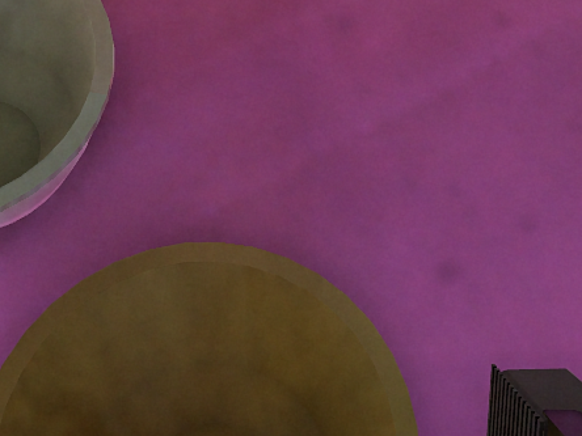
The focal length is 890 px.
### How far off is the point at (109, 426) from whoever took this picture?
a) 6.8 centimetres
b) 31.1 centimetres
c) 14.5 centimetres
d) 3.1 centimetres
c

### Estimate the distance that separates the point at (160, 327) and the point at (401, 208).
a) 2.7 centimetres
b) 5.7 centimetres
b

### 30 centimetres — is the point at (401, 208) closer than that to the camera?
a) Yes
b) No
a

